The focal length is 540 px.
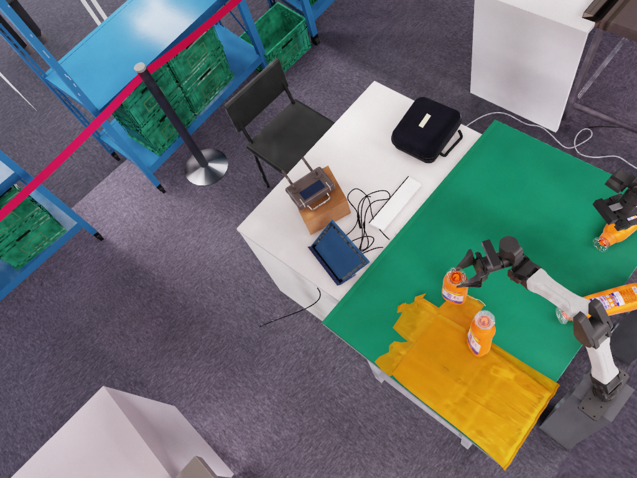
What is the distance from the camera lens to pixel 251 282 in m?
3.12

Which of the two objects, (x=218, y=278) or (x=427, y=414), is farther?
(x=218, y=278)

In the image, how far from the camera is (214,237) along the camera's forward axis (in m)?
3.32

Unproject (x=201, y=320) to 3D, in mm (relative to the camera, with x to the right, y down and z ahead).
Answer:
(-672, 465, 3070)

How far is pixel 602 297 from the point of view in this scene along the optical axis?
1.88 m

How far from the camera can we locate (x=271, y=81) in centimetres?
288.3

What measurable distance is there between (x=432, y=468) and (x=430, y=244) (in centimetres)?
107.6

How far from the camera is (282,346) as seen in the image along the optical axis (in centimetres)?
289.5

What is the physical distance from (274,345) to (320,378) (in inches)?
12.42

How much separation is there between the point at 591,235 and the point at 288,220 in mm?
1233

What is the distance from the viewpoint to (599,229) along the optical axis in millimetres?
2067

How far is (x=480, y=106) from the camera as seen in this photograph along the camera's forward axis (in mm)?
3366

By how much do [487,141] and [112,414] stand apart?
192.9 cm

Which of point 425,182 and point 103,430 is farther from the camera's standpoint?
point 425,182

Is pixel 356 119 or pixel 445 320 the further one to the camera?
pixel 356 119

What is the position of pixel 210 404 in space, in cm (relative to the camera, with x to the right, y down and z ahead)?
(-57.0, 87.2, 282.9)

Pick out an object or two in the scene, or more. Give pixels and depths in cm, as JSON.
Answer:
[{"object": "tablet", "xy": [340, 253], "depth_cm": 216.3}, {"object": "flat sheet", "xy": [489, 407], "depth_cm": 185.0}, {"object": "carton", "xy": [331, 212], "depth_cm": 226.9}, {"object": "black case", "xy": [423, 119], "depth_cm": 238.4}, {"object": "remote control", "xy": [310, 186], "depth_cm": 226.9}, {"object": "chair", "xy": [283, 150], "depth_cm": 292.7}]

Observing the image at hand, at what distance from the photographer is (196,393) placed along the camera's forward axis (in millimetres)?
2874
